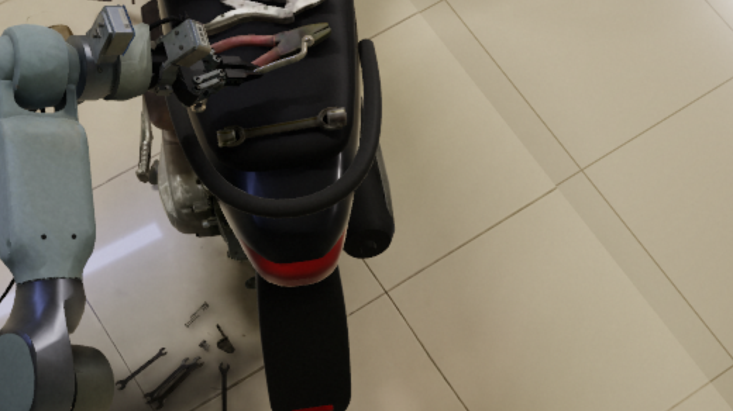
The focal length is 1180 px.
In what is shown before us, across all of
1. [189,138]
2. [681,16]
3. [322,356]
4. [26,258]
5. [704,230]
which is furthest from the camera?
[681,16]

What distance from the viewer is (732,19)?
8.697 feet

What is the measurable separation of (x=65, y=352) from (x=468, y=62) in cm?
152.1

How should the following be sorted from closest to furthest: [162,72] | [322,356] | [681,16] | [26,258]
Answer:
[26,258] < [162,72] < [322,356] < [681,16]

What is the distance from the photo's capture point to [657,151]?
2.50 metres

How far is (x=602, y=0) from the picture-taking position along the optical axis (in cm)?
265.4

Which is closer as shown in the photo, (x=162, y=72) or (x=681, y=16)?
(x=162, y=72)

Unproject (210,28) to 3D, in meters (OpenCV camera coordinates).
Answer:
(-0.206, -0.234, 1.573)

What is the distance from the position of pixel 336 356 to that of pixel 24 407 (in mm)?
525

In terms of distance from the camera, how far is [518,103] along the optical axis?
253.4 cm

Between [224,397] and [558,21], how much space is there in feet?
3.64

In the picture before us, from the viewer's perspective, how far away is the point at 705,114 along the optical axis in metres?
2.55

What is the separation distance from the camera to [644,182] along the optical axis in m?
2.47

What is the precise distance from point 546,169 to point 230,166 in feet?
3.56

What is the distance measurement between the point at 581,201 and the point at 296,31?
1050mm

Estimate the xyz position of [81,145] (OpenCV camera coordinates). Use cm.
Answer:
(-31.4, -6.6, 130.4)

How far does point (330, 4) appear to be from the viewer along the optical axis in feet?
5.31

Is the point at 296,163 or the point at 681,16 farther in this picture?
the point at 681,16

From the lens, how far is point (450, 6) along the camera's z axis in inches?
103.43

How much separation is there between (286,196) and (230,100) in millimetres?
148

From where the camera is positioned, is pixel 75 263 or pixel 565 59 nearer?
pixel 75 263

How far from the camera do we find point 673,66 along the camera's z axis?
8.502 feet

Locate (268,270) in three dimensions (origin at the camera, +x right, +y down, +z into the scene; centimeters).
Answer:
(-12.4, 8.3, 150.0)
